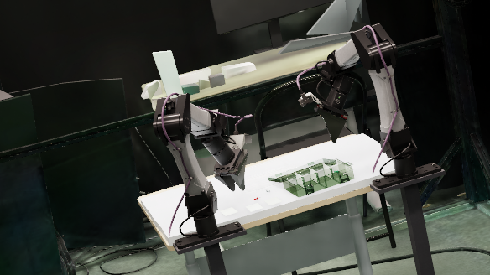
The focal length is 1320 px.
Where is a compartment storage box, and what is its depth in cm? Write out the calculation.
Pixel: (293, 184)
Edges: (283, 186), (352, 164)
Apparent size = √((352 − 283)² + (186 − 164)²) = 72 px
Actual size ≈ 22.4 cm
Depth = focal length × actual size / apparent size = 1320 × 22.4 / 72 = 410.7 cm
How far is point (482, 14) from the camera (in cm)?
519.7
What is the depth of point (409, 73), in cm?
539.1
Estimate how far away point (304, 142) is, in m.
5.33
